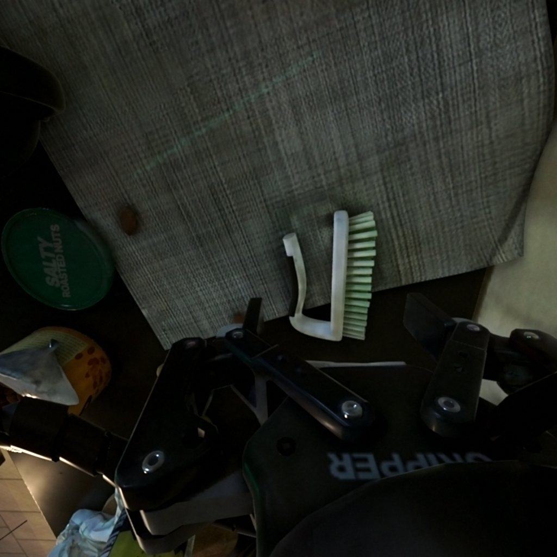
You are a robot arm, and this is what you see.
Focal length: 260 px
Report the depth value at pixel (208, 189). Report lengths in m. Reply in plain English.
=> Roughly 0.198 meters.
how far away is the green lid at (56, 236) from the camera in this shot
Report lengths in m. Reply in plain English.
=> It's 0.206 meters away.
nearer the camera? pixel (490, 339) or pixel (547, 123)
Reply in plain English.
=> Pixel (490, 339) is the nearer one.
More than 0.15 meters between the camera and pixel (125, 373)? Answer yes or no.
=> yes
